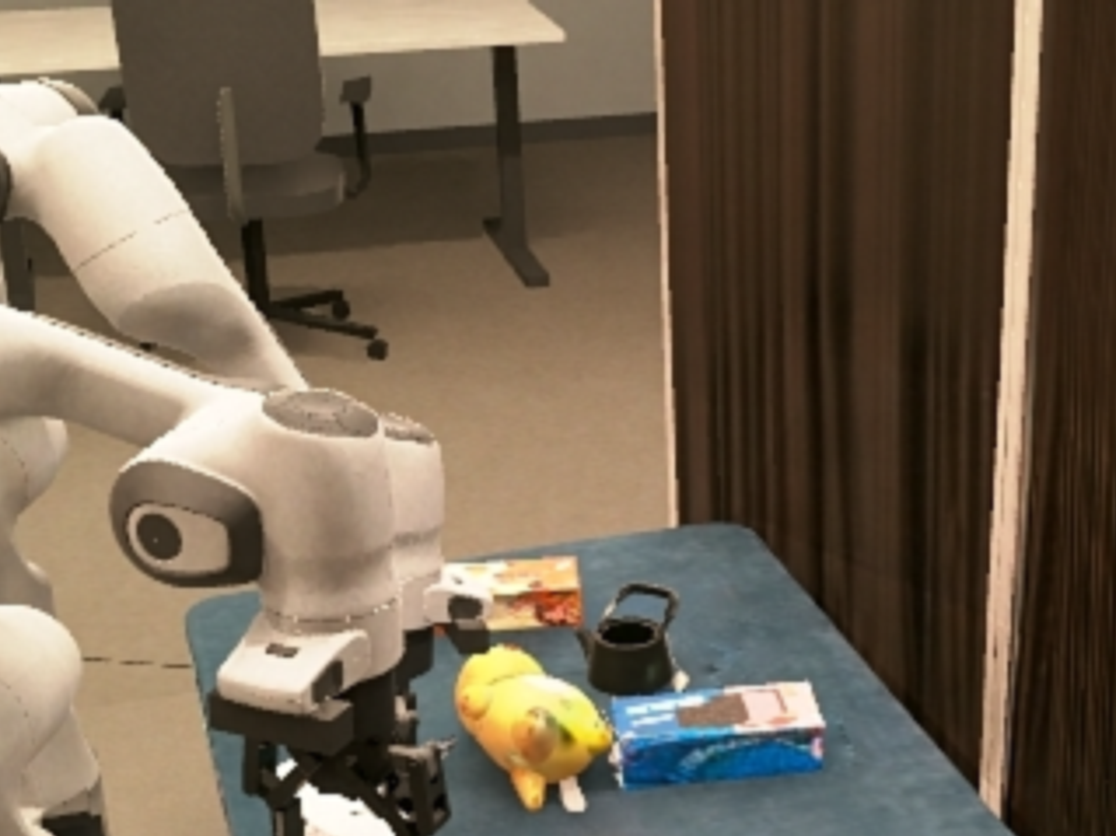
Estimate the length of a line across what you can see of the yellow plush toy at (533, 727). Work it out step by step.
Real span ≈ 10.7 cm
Opposite edges: (493, 758), (581, 692)
Span in pixels = √((581 - 493)² + (758 - 692)²) = 110 px
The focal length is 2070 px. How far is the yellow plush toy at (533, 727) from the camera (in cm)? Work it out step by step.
Distance = focal length × real span / span in pixels = 2070 × 10.7 / 110 = 201.4 cm
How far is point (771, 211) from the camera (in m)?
2.56
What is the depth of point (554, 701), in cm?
205.7
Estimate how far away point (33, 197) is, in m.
1.73
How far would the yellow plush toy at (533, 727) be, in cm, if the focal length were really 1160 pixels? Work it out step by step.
Distance = focal length × real span / span in pixels = 1160 × 10.7 / 110 = 112.8 cm
